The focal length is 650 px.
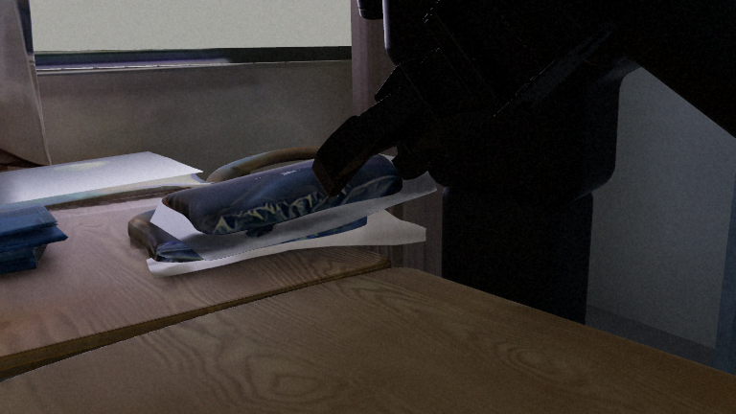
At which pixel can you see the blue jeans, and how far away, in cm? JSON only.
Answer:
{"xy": [29, 240], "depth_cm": 86.4}

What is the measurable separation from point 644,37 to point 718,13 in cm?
4.8

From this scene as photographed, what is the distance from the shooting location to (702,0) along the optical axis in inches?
17.47

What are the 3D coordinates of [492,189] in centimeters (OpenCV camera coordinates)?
(16.0, -2.3, 84.0)

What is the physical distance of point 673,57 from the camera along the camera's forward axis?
459 millimetres

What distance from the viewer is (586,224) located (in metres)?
0.862

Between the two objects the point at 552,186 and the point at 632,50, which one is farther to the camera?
the point at 552,186

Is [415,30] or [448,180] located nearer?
[415,30]

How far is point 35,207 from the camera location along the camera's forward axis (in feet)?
3.203

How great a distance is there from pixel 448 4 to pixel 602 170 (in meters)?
0.424

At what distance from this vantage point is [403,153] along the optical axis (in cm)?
60.6

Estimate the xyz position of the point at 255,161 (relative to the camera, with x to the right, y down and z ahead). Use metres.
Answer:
(-0.304, -0.123, 1.756)

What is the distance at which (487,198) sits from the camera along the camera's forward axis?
2.788 ft

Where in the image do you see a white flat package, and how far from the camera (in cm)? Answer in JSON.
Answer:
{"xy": [17, 187], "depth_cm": 126.1}

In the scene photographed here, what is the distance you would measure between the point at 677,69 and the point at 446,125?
0.168 meters

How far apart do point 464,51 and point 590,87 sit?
0.335 m

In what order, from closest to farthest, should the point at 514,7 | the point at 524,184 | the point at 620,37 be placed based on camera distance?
the point at 514,7 < the point at 620,37 < the point at 524,184

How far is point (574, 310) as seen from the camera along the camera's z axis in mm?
876

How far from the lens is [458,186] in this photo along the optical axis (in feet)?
2.897
